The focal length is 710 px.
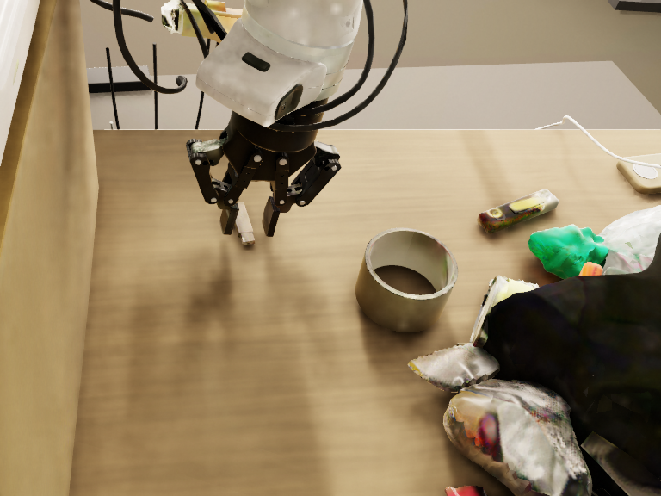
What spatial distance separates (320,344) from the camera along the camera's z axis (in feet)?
2.039

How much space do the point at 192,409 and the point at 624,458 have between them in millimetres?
331

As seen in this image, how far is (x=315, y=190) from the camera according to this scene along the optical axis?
654 millimetres

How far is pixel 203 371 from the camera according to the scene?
0.586 m

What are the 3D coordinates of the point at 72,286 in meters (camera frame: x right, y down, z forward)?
(-0.191, 0.028, 0.524)

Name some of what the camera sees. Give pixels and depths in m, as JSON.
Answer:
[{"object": "rectangular bar", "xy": [508, 211], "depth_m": 0.756}, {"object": "memory stick", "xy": [247, 234], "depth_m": 0.688}, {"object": "tape roll", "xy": [431, 259], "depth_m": 0.675}, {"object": "crumpled bag", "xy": [508, 423], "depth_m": 0.537}]

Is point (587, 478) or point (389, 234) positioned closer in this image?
point (587, 478)

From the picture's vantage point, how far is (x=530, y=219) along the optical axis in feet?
2.547

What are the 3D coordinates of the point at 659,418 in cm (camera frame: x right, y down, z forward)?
(24.3, 12.6, 52.3)

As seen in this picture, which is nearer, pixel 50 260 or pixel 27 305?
pixel 27 305

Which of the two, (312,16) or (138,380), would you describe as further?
(138,380)

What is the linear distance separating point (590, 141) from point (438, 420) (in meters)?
0.476

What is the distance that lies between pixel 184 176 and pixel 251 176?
0.147 m

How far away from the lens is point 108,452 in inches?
20.75

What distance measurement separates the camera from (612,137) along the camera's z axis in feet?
2.976

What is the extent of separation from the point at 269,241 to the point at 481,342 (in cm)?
22.6

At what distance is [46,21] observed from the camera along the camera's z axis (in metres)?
0.438

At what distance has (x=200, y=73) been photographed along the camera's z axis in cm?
49.6
